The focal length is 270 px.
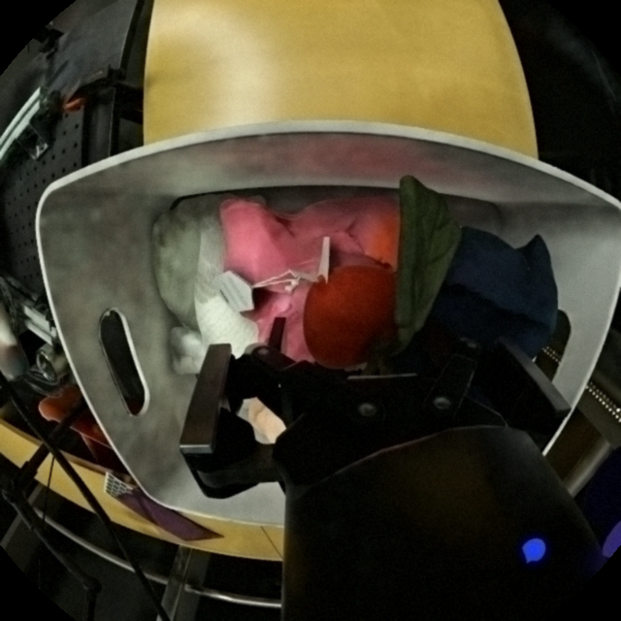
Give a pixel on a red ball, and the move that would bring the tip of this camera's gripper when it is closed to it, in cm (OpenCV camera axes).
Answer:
[370,299], offset (0.3, -1.3, -3.3)

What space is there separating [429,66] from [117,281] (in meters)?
0.365

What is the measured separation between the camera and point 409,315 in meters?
0.122

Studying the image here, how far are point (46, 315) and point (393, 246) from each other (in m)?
0.400

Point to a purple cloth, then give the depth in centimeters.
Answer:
(137, 505), 51.0 centimeters

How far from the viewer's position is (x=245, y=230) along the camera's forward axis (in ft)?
0.512

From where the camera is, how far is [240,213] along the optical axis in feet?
0.498

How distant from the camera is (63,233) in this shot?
11.5 centimetres

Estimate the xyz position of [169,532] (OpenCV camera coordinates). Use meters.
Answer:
(-0.461, 0.725, 0.575)

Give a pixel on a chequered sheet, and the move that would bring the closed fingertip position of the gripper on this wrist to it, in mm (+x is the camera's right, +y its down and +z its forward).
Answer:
(116,487), offset (-568, 485, 313)

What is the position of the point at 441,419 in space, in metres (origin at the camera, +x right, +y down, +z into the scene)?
(0.041, 0.035, 0.073)

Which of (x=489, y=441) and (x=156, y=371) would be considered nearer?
(x=489, y=441)

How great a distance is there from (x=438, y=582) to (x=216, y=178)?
212 mm

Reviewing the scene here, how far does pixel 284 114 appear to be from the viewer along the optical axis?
0.209 meters

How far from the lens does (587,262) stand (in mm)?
126

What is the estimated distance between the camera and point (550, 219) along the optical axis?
16.0 cm

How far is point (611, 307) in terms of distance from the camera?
10.4cm

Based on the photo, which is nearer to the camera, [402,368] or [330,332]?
[330,332]

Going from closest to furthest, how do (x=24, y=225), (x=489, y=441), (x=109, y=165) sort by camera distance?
(x=489, y=441)
(x=109, y=165)
(x=24, y=225)

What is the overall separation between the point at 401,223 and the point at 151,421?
0.266m
